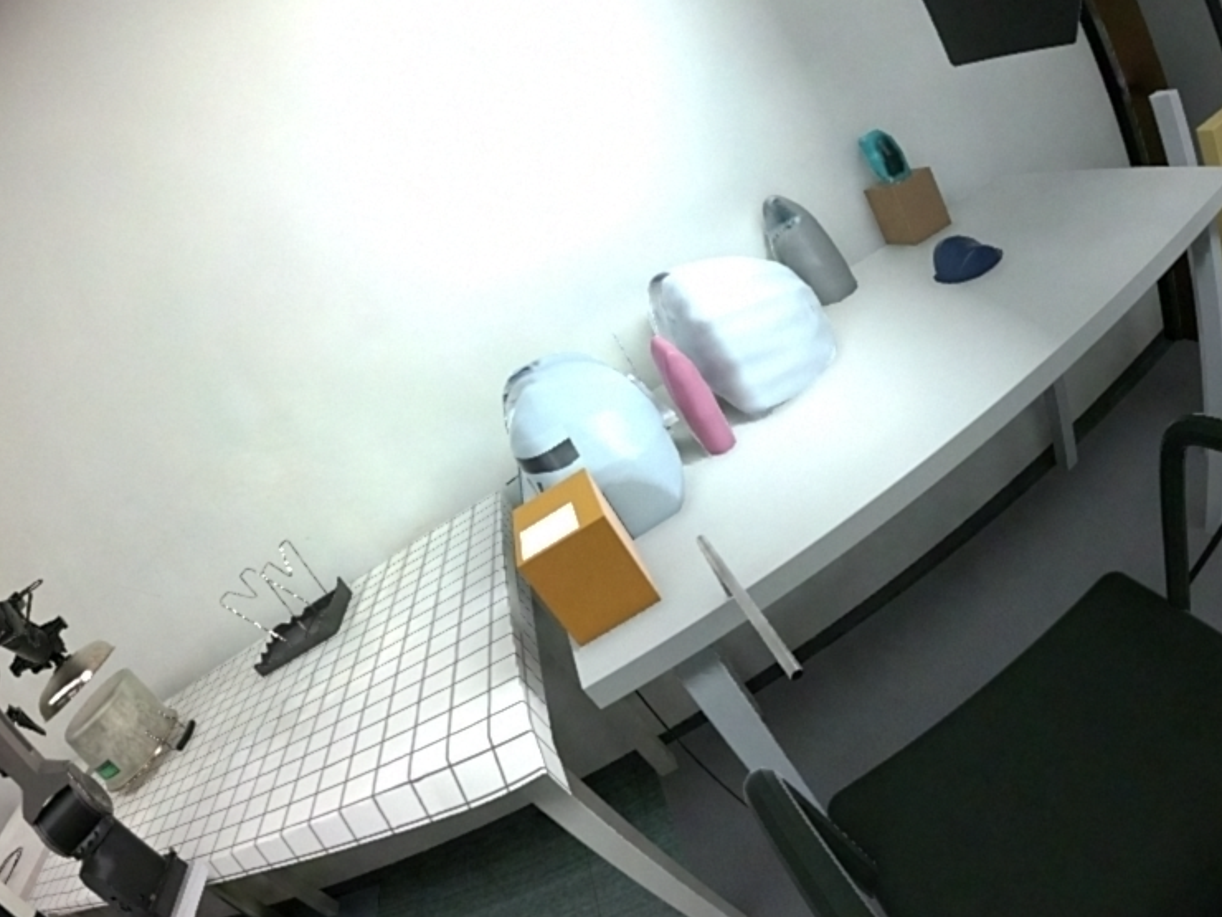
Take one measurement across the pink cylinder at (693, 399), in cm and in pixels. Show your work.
Real size ≈ 16.6 cm
Opposite edges: (657, 335), (724, 454)
Apparent size = √((724 - 657)² + (454 - 335)²) = 137 px
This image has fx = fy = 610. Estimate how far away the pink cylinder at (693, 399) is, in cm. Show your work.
Depth = focal length · real size / apparent size = 610 · 16.6 / 137 = 73.9 cm
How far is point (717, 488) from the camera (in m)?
0.671
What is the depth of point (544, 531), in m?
0.542
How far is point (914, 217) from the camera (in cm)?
99.1
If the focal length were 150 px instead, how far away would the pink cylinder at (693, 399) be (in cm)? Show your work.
Depth = focal length · real size / apparent size = 150 · 16.6 / 137 = 18.2 cm
